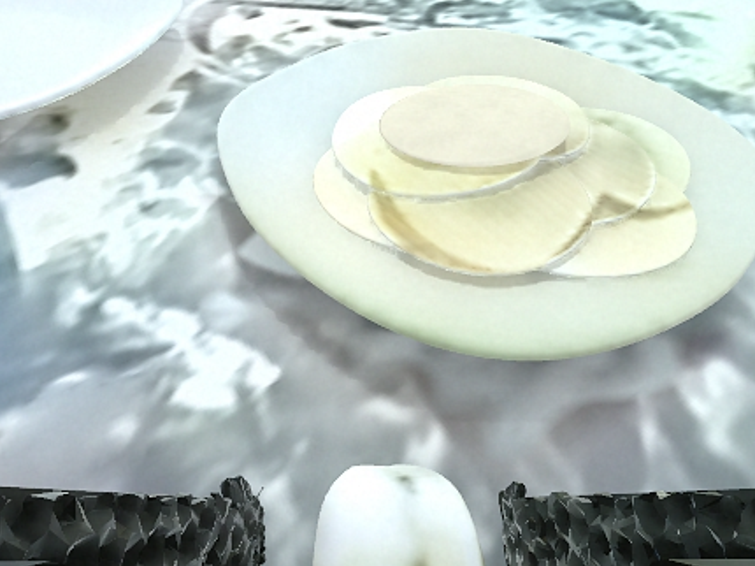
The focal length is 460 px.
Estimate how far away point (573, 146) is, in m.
0.175
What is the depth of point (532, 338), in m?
0.115
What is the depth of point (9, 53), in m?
0.238
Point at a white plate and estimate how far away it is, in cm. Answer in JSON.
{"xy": [460, 308], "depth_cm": 12.6}
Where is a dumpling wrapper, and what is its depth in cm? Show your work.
Pixel: (480, 129)
Edge pixels: (379, 125), (570, 125)
Size in pixels = 570 - 379 = 191 px
Physical size: about 7.2 cm
Depth = focal length * physical size / size in pixels = 460 * 7.2 / 191 = 17.3 cm
